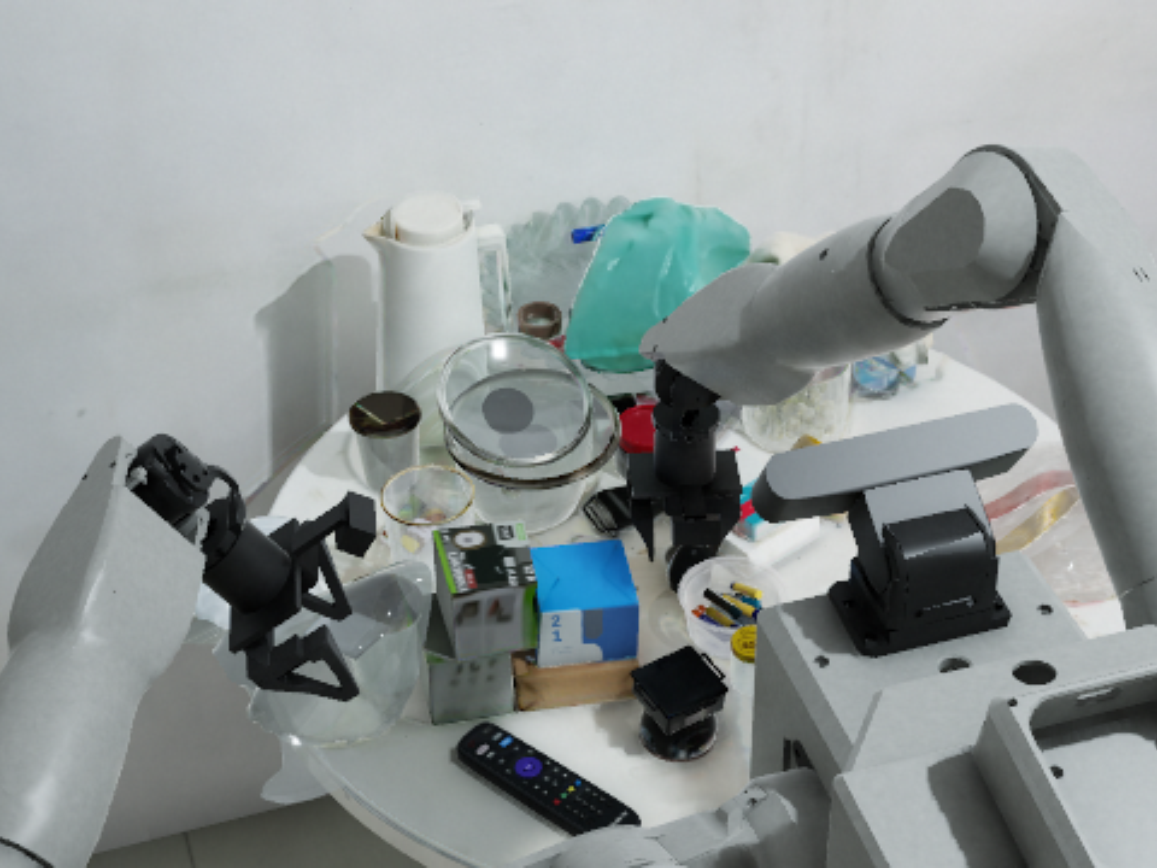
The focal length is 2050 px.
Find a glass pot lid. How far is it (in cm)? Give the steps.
Position in the image: (509, 379)
Edge pixels: (436, 400), (592, 400)
Apparent size = 592 - 436 = 156 px
Real size: about 15.7 cm
Depth = focal length * real size / apparent size = 2050 * 15.7 / 156 = 206.3 cm
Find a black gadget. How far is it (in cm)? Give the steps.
Position in the image: (683, 690)
Edge pixels: (673, 651), (690, 761)
Apparent size = sqrt((690 - 673)^2 + (761 - 651)^2) = 111 px
Real size: about 9.8 cm
Depth = focal length * real size / apparent size = 2050 * 9.8 / 111 = 181.0 cm
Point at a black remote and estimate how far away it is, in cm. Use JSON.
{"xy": [560, 794], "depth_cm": 177.0}
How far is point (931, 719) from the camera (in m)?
1.093
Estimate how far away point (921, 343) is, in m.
2.129
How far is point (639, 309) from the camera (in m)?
2.048
